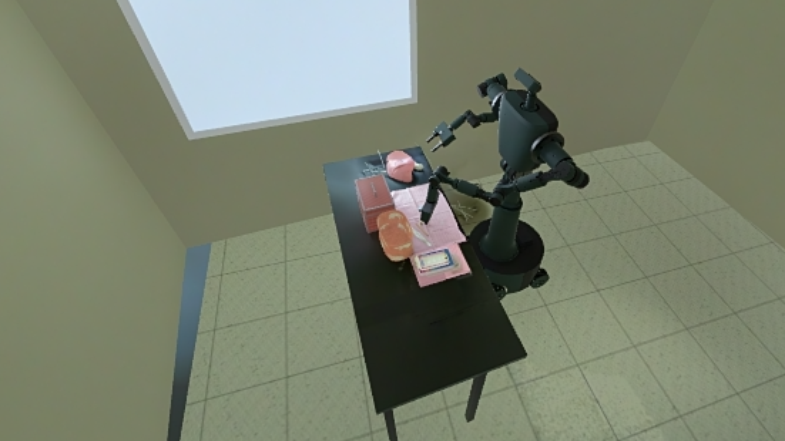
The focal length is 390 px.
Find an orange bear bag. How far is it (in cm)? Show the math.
Pixel: (399, 225)
Endpoints: (388, 210), (404, 258)
Size in the image = sqrt((404 - 388)^2 + (258 - 210)^2) = 51 px
Physical size ≈ 24.5 cm
Depth = focal length * physical size / size in the image = 390 * 24.5 / 51 = 187.4 cm
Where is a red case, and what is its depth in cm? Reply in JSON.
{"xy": [375, 198], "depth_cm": 185.2}
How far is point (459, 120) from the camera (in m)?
2.179
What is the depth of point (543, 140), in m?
1.649
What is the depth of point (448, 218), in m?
1.995
